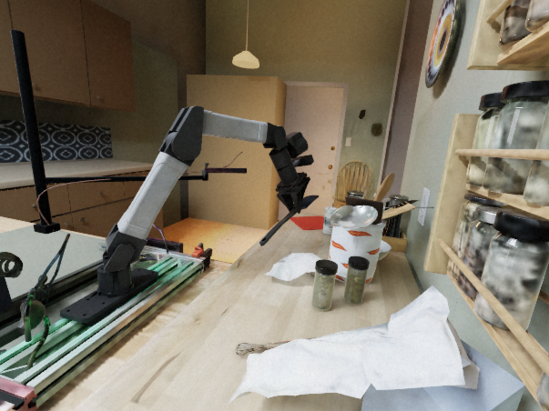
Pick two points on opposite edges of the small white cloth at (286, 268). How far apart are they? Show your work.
Physical span ≈ 15.1 cm
Opposite edges: (269, 275), (318, 256)
Span in pixels = √((318 - 269)² + (275 - 256)²) = 53 px
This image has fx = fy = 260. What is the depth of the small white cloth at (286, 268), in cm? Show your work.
Depth = focal length × physical span / span in pixels = 260 × 15.1 / 53 = 74.1 cm
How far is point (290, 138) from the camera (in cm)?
77.1
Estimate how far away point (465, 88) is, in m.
0.60
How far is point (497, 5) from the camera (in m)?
0.31
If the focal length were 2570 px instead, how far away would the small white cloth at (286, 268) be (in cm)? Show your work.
Depth = focal length × physical span / span in pixels = 2570 × 15.1 / 53 = 732.2 cm
